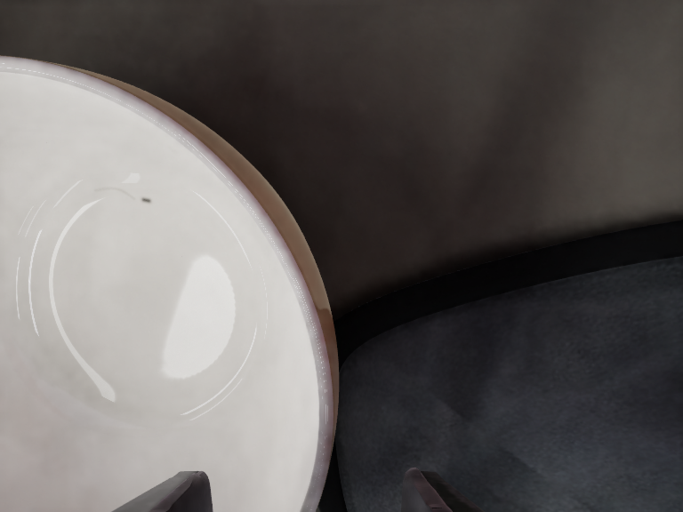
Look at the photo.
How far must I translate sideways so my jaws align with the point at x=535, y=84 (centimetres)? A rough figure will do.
Right 5 cm.

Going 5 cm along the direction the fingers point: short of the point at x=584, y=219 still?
Yes.

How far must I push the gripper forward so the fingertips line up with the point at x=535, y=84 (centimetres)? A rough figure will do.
8 cm.

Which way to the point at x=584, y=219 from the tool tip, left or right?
Right.

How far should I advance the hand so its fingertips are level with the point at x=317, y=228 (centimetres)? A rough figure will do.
7 cm.

